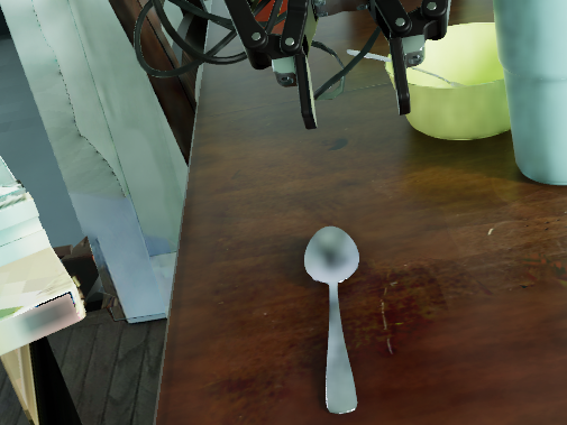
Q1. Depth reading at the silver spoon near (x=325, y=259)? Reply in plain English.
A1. The silver spoon near (x=325, y=259) sits about 58.2 centimetres away.

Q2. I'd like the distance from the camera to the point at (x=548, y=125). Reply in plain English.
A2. Depth: 58.6 centimetres.

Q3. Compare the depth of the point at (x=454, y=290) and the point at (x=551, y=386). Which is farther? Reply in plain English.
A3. The point at (x=454, y=290) is farther.

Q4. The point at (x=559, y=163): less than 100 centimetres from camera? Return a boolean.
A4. True

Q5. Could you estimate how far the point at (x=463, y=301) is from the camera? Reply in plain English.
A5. Close to 52.7 centimetres.

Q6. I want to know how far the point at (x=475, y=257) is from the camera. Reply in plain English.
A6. 56.1 centimetres, roughly.

